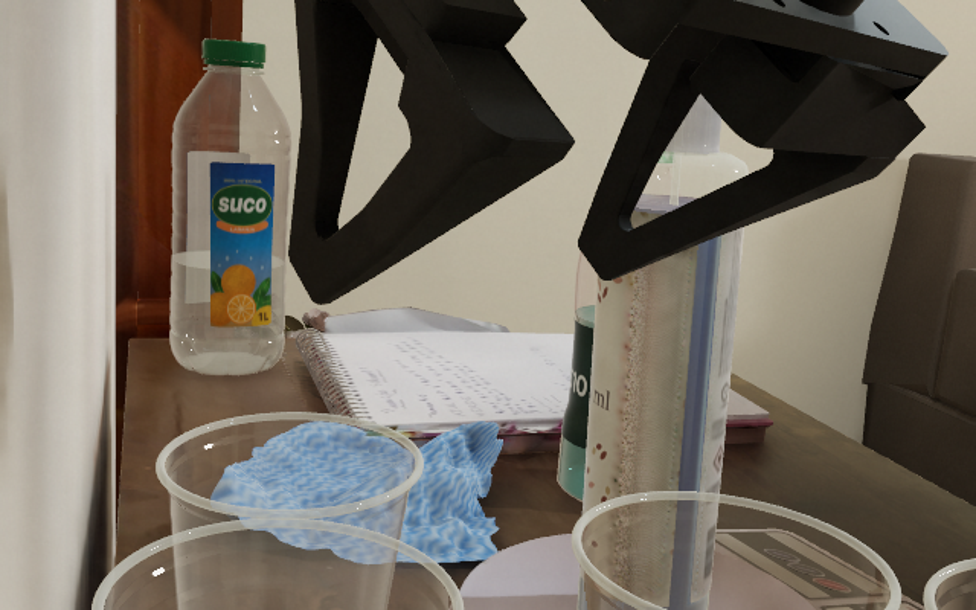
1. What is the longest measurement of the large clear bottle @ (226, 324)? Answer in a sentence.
The actual length of the large clear bottle @ (226, 324) is close to 8.6in.
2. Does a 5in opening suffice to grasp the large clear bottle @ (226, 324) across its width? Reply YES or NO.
YES
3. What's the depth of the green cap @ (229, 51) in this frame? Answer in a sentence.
By my estimate, the green cap @ (229, 51) is 27.9in from the camera.
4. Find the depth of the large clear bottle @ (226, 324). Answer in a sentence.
Measured from the camera, the large clear bottle @ (226, 324) is 28.8in away.
